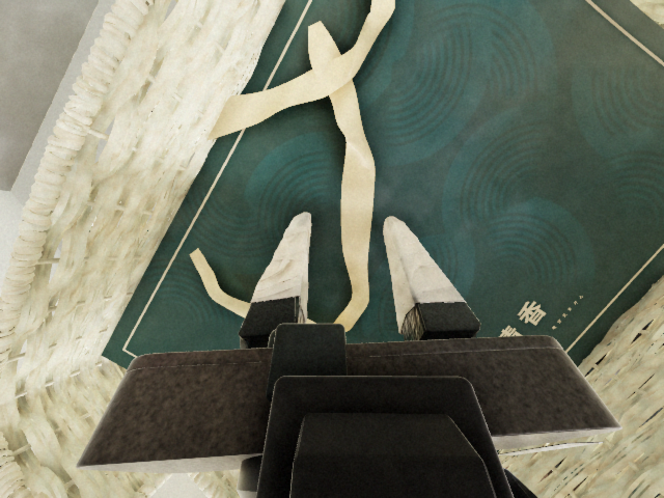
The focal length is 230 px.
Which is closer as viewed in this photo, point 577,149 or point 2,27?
point 577,149

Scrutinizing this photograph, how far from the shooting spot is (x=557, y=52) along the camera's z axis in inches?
4.43

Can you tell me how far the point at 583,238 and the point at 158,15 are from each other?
0.220 metres

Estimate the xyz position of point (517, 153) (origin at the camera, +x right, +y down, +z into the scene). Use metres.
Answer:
(0.097, -0.050, 0.121)

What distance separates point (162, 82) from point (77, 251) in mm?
79

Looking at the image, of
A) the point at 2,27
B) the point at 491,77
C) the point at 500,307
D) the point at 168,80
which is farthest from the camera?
the point at 2,27

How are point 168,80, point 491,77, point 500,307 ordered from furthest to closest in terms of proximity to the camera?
point 500,307
point 491,77
point 168,80

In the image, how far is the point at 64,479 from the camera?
0.348ft

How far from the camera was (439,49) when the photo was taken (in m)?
0.112

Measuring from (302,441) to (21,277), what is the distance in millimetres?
127

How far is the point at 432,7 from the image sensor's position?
10.9 centimetres

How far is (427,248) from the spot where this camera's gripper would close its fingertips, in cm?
4.8

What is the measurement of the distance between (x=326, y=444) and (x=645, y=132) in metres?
0.202

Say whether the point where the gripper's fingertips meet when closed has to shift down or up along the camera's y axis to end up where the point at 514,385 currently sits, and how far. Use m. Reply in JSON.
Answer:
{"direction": "down", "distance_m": 0.043}

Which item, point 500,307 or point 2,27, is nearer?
point 500,307

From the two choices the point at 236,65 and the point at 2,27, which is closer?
the point at 236,65

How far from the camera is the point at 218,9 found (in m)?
0.091

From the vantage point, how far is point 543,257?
0.131 meters

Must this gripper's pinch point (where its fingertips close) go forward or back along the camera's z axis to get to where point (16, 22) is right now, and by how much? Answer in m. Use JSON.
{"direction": "forward", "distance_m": 0.109}

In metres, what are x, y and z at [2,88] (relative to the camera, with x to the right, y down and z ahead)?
(-0.361, -0.176, 0.253)

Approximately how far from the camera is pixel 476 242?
0.130 metres

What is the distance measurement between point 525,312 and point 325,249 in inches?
4.85

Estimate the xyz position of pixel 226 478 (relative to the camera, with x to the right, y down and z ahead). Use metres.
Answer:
(-0.062, 0.134, 0.135)

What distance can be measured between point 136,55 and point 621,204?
9.13 inches

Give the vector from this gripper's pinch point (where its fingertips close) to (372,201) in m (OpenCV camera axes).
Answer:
(0.014, -0.013, 0.002)

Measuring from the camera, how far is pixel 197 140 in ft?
0.382

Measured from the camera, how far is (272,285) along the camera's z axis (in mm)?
79
